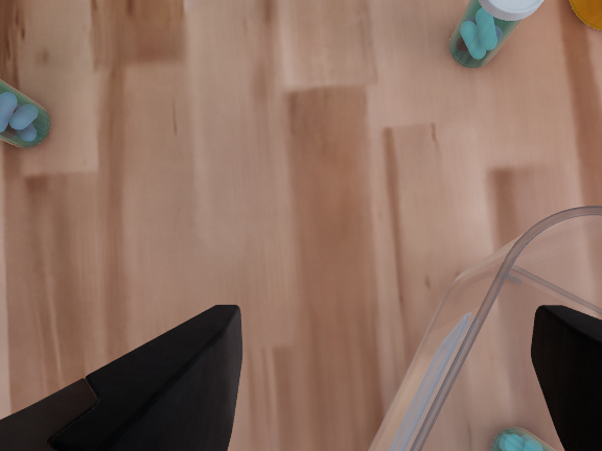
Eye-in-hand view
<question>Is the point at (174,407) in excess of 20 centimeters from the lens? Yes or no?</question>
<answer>no</answer>
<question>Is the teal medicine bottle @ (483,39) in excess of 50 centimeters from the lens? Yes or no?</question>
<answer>no</answer>
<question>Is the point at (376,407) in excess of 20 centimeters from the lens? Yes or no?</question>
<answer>yes</answer>
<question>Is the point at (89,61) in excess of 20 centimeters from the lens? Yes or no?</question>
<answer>yes</answer>
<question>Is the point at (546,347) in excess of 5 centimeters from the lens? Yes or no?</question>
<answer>yes</answer>
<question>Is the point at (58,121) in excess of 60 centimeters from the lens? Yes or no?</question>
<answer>no</answer>
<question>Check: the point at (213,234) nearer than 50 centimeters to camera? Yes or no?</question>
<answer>yes</answer>
